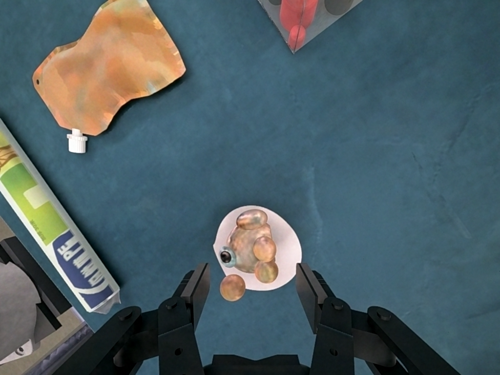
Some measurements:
Operator: In which direction and by how much should the end effector translate sideways to align with the orange spout pouch at [119, 42]? (Unit: millimeters) Use signs: + is right.
Robot: -129
Operator: In which direction and by how much should the end effector translate sideways to align with the point at [402, 21]? (Unit: millimeters) Positive means right.
Robot: 156
Operator: In which direction and by how much should the end effector translate sideways to align with the point at [326, 32]? (Unit: millimeters) Use signs: + is right.
Robot: 81
Operator: In which direction and by how much should the end effector translate sideways to align with the point at [165, 52]? (Unit: millimeters) Positive means right.
Robot: -92
